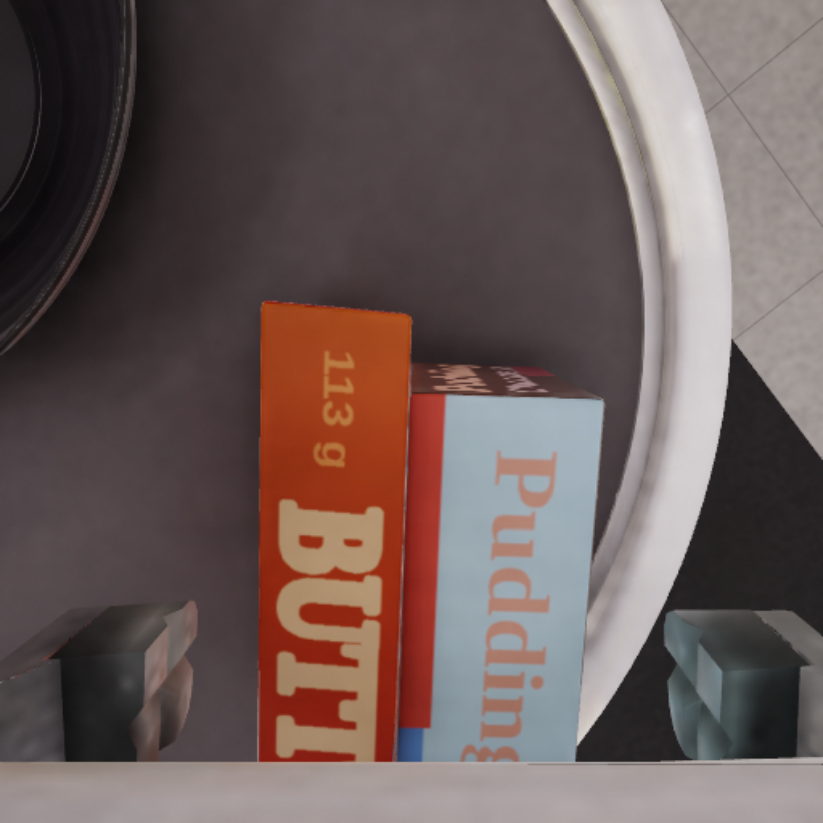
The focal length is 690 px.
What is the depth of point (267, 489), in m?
0.102
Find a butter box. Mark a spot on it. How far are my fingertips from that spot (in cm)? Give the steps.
Where the fingertips would meet: at (427, 661), depth ~ 10.4 cm
Butter box: at (336, 476), depth ~ 10.2 cm
Forward = object depth - fingertip depth = 10.2 - 10.4 = -0.2 cm
Right of the fingertips ~ -1.3 cm
Down from the fingertips ~ -2.8 cm
Total distance = sqrt(forward**2 + right**2 + down**2) = sqrt((-0.2)**2 + (-1.3)**2 + (-2.8)**2) = 3.1 cm
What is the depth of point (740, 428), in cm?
32.9
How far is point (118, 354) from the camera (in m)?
0.152
